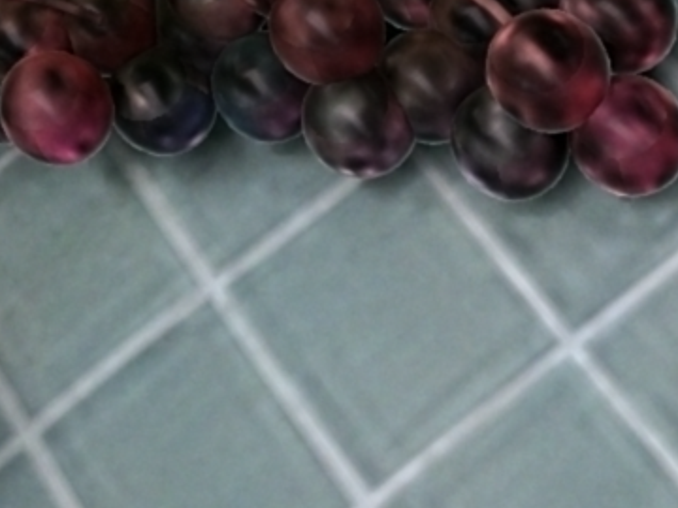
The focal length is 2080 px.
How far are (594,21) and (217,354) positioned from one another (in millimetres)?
79

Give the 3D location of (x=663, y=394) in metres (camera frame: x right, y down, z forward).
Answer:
(0.047, 0.020, 0.298)

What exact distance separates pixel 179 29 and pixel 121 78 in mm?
12

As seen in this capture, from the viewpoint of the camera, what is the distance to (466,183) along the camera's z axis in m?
0.325

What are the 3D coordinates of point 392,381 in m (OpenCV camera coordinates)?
(0.008, 0.019, 0.315)

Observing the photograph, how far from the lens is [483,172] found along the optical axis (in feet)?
1.007

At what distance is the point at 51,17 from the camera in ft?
1.091

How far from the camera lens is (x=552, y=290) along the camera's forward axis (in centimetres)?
31.1

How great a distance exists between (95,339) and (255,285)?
2.8 centimetres

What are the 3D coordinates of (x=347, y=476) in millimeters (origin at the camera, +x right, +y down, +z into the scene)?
(1, 33, 311)

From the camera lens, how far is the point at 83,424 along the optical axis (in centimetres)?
33.1

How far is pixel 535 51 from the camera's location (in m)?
0.293

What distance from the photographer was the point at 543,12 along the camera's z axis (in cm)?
29.8

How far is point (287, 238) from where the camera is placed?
33.2 cm

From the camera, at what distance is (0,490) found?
1.088 feet
